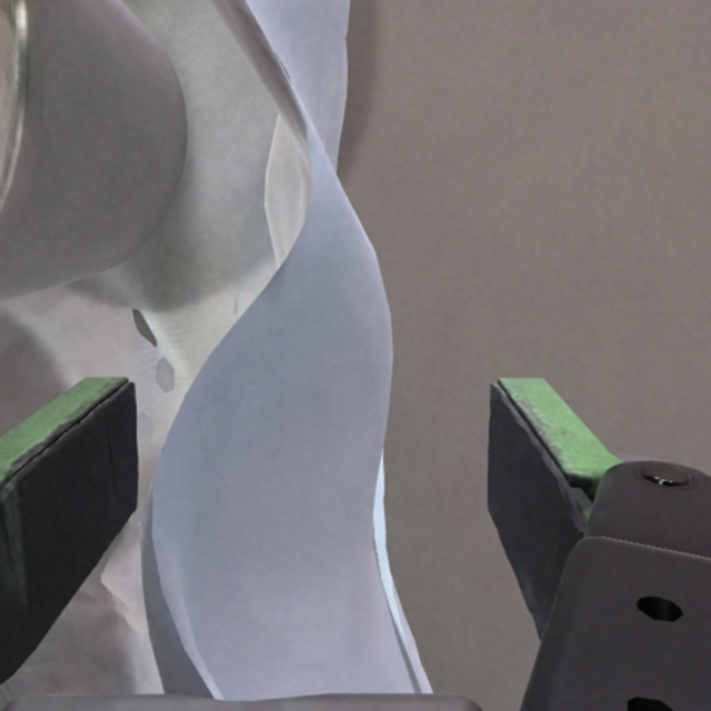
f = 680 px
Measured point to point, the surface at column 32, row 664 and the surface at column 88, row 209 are 35.9 centimetres apart.
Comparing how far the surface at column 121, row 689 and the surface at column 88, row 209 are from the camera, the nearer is the surface at column 88, row 209.
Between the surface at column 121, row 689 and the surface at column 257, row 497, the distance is 47.1 centimetres.
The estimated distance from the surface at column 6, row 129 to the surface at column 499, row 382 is 24.5 centimetres.
